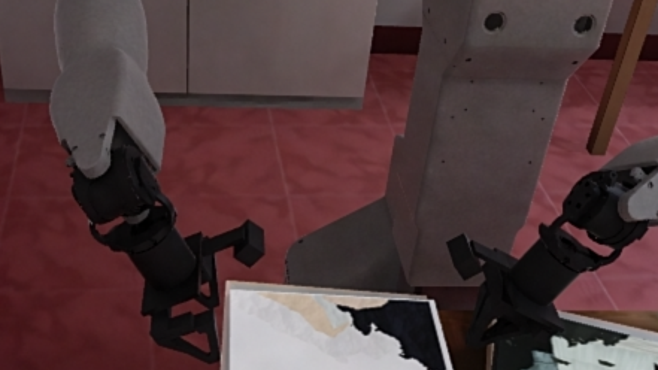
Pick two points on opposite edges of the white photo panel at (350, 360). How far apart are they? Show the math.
Actual size ≈ 25.8 cm
Edge pixels: (228, 356), (451, 365)
Size in pixels = √((451 - 228)² + (365 - 356)²) = 223 px
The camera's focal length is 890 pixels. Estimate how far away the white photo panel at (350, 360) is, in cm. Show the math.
Distance from the camera = focal length × actual size / size in pixels = 890 × 25.8 / 223 = 103.0 cm
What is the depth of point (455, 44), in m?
1.20
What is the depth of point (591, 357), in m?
1.05
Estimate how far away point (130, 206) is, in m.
0.85
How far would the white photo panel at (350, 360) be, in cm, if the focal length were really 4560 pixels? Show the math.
Distance from the camera = focal length × actual size / size in pixels = 4560 × 25.8 / 223 = 527.6 cm
